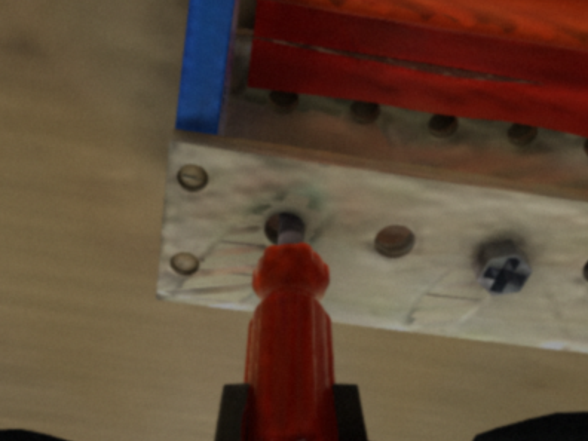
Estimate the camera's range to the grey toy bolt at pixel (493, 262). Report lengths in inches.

That's 10.0 in.

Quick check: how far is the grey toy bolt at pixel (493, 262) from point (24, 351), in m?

Roughly 0.325 m in a straight line.

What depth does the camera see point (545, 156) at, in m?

It's roughly 0.367 m from the lens.

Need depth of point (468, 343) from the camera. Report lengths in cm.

Maybe 45.4 cm.

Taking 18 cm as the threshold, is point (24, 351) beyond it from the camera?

Yes

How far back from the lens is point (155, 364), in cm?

Maybe 46.4 cm.

